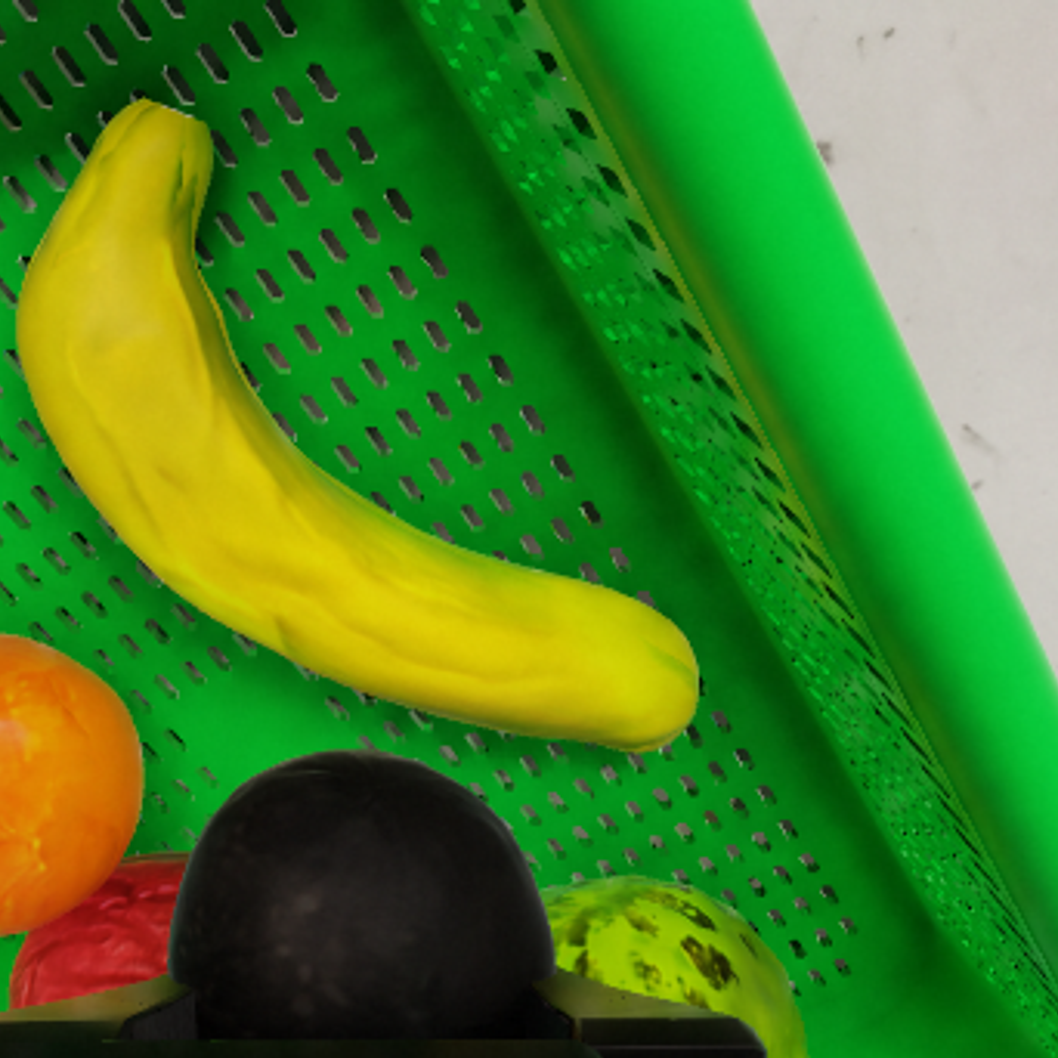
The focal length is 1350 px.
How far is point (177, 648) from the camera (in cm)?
27.1
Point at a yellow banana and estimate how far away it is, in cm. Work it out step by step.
Location: (242, 487)
Endpoints: (55, 217), (545, 738)
Apparent size = sqrt((545 - 55)^2 + (738 - 217)^2) = 715 px
True size: about 12.1 cm
Distance = focal length * true size / apparent size = 1350 * 12.1 / 715 = 22.8 cm
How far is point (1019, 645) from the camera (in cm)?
16.0
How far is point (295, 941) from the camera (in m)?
0.168
